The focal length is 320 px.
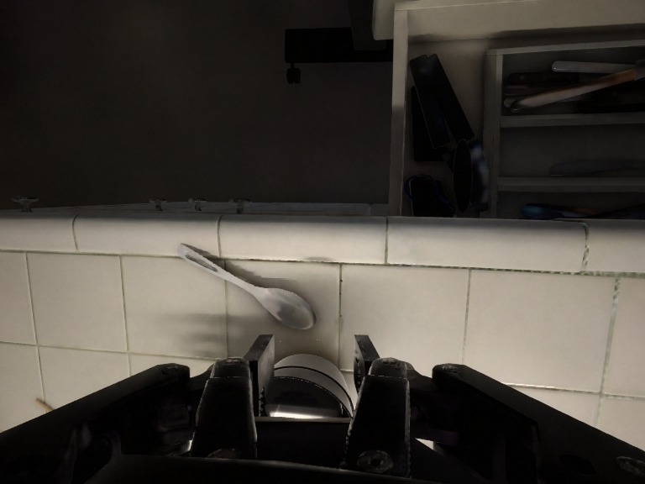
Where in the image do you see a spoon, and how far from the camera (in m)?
(280, 310), 0.305 m

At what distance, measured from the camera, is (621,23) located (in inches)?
14.47

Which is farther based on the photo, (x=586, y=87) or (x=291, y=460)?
(x=586, y=87)

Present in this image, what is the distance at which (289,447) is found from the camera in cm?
6.8

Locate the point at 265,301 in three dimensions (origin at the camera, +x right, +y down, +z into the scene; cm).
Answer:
(-5.3, 5.5, 30.2)

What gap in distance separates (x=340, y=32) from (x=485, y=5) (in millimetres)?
819

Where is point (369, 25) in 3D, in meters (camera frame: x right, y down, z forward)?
(0.126, -0.586, 0.878)

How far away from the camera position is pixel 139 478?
23 mm

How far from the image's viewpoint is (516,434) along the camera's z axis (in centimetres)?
7.7

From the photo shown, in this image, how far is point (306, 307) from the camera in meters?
0.297

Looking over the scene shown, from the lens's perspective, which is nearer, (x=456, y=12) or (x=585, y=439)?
(x=585, y=439)

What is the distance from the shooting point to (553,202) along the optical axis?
41.9 cm

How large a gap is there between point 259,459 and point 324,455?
0.013 meters

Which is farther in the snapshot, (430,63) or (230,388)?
(430,63)

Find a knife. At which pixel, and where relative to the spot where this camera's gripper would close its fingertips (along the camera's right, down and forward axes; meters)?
[531, 102], offset (0.256, -0.222, 0.236)

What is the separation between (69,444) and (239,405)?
0.112 ft

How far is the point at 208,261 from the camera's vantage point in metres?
0.305

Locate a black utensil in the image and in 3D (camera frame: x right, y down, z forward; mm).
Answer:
(473, 160), at (188, -101, 404)

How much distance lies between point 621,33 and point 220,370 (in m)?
0.558

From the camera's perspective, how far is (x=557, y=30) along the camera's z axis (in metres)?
0.387
